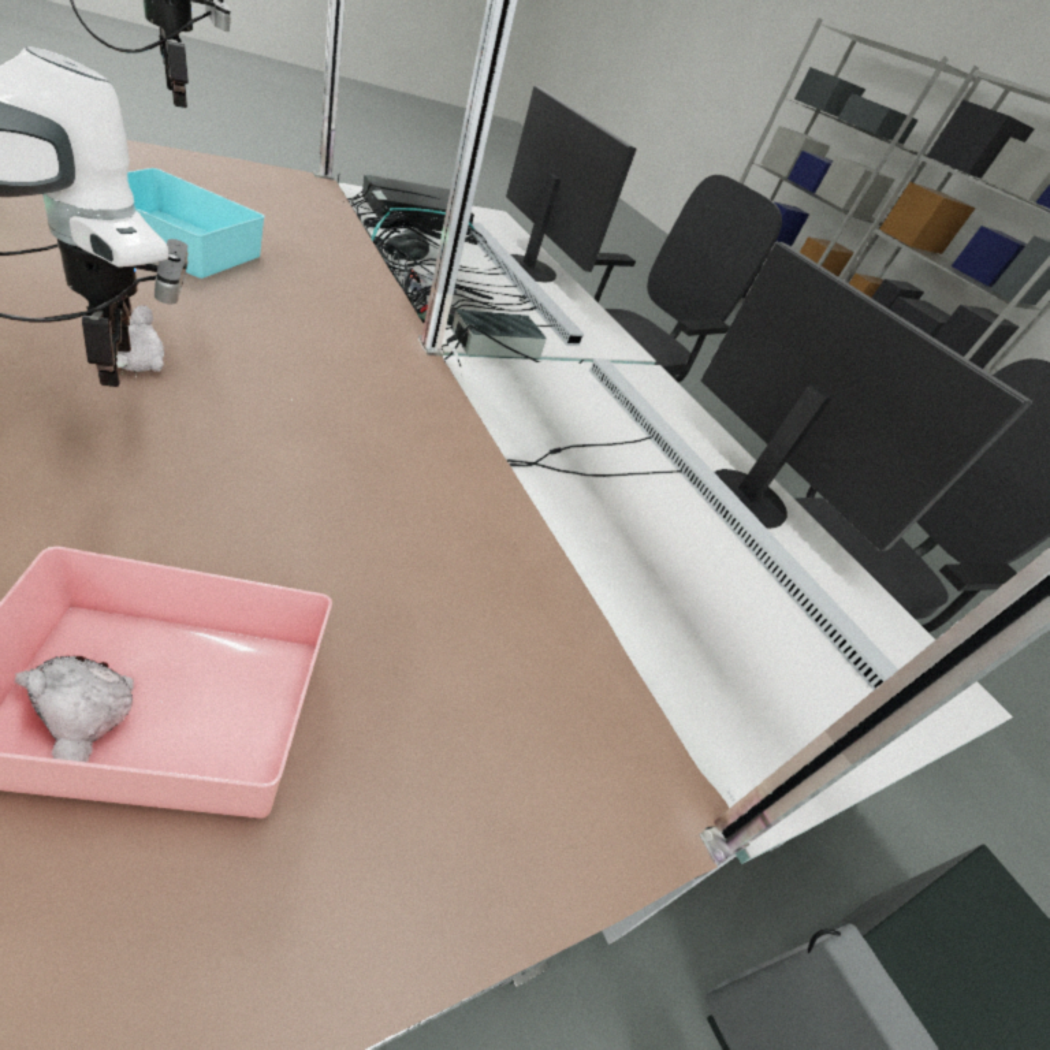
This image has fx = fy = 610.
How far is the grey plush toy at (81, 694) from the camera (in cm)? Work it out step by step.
Actual span: about 9.3 cm
Endpoints: (63, 656), (101, 736)
Apparent span = sqrt((101 - 63)^2 + (736 - 656)^2) = 89 px
Depth = focal length * actual span / apparent span = 610 * 9.3 / 89 = 63.7 cm
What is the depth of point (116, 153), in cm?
66.8
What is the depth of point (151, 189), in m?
1.56
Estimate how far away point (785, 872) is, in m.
1.59
